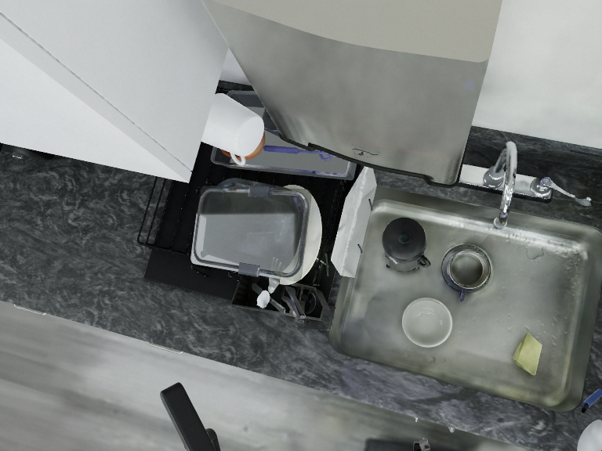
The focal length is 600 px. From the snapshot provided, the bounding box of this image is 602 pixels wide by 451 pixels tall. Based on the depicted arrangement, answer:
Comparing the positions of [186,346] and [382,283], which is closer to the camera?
[186,346]

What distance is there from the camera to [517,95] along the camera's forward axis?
107.2 centimetres

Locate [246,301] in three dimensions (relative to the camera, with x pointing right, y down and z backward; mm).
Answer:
(-122, 171, -1334)

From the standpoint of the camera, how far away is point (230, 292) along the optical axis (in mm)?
1372

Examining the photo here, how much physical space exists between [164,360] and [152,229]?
911 millimetres

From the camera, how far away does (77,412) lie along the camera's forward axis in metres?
2.224

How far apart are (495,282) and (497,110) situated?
0.455m

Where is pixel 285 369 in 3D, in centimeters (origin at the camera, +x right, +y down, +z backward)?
(-3.4, 32.0, -132.6)

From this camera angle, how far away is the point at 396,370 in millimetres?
1284

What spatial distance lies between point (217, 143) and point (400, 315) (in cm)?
60.8

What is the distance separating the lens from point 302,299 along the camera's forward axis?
1.321 m

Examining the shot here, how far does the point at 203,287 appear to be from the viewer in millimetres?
1386

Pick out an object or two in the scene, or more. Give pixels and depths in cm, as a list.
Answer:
- white bowl [422,317]: 142.8 cm
- white rectangular slab [356,227]: 134.5 cm
- tap lever [584,200]: 119.7 cm
- clear plastic bin lid [247,235]: 119.0 cm
- blue bottle brush [291,149]: 129.3 cm

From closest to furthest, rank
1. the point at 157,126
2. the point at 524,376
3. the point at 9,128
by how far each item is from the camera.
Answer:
the point at 157,126 → the point at 9,128 → the point at 524,376

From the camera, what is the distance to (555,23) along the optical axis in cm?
83.4

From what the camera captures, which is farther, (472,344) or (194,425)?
(472,344)

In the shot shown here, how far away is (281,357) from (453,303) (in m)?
0.437

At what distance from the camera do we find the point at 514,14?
0.838 metres
